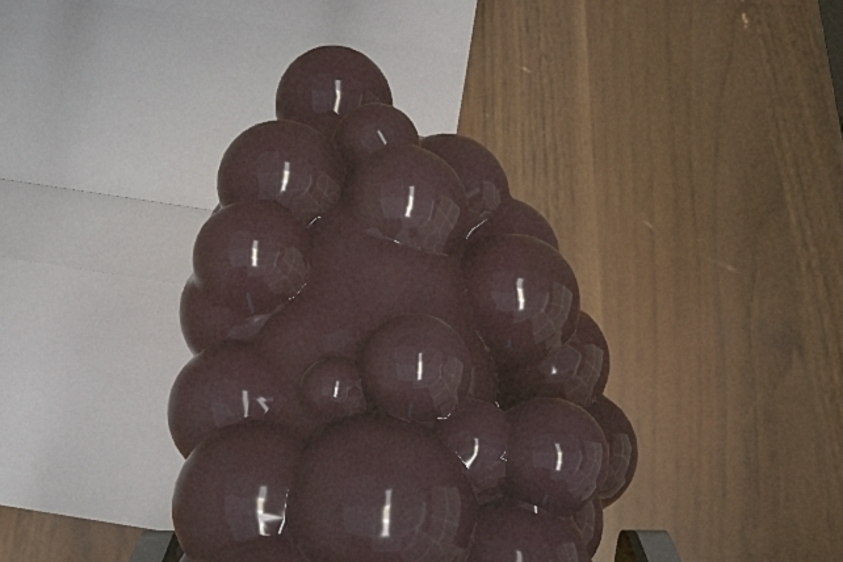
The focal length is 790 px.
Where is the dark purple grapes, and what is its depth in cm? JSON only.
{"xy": [324, 370], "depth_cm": 10.5}
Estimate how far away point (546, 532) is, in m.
0.102
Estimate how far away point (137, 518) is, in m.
0.233
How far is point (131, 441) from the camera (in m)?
0.248
